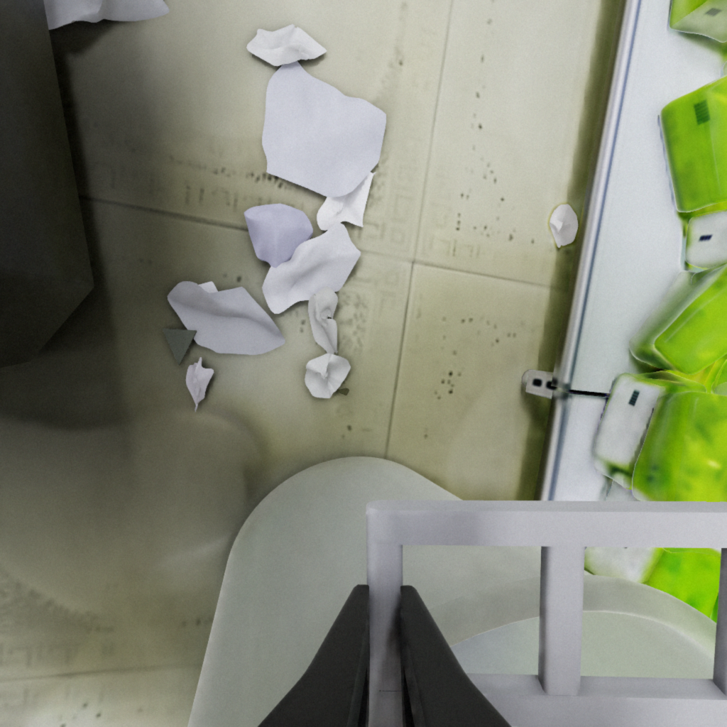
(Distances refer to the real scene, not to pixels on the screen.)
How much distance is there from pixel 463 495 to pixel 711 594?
267 mm

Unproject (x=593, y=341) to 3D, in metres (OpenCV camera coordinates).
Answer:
(0.245, -0.024, 0.459)

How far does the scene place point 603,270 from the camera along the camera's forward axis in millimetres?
452

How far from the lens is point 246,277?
0.470 metres

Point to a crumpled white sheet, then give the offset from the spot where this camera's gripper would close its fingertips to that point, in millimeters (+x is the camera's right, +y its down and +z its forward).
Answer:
[290, 279], offset (-83, -146, 366)

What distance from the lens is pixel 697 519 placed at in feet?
0.295

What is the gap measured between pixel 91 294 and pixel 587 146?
0.622 meters

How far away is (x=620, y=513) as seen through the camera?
0.297ft

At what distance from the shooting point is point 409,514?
9.3cm

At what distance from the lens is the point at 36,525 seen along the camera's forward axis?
44.0 cm

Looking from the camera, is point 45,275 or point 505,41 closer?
point 45,275

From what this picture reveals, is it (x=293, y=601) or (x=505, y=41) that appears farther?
(x=505, y=41)

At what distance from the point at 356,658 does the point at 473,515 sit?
0.038 m

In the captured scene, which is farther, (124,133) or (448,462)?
(448,462)

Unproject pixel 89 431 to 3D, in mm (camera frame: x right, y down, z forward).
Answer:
(-282, 70, 444)

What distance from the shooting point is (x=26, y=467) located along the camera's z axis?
432 mm

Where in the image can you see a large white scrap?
(313,156)

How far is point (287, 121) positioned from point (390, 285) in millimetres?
207

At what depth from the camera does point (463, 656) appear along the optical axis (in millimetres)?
511
